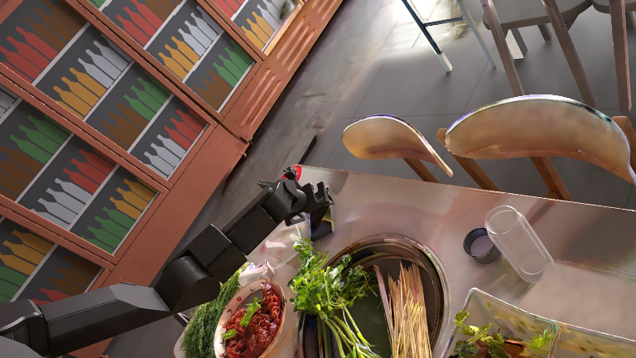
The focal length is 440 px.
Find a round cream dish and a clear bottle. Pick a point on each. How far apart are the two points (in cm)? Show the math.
Round cream dish: pixel (219, 354), depth ≈ 110.5 cm
Clear bottle: pixel (517, 234), depth ≈ 67.9 cm
Gap in the image plane ≈ 65.9 cm
Depth gap = 110.5 − 67.9 = 42.6 cm
Distance = √(gap in the image plane² + depth gap²) = √(65.9² + 42.6²) = 78.5 cm
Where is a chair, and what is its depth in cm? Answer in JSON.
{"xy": [511, 133], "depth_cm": 101.8}
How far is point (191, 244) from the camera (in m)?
1.00
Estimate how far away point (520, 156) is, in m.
1.07
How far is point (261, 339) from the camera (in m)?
1.03
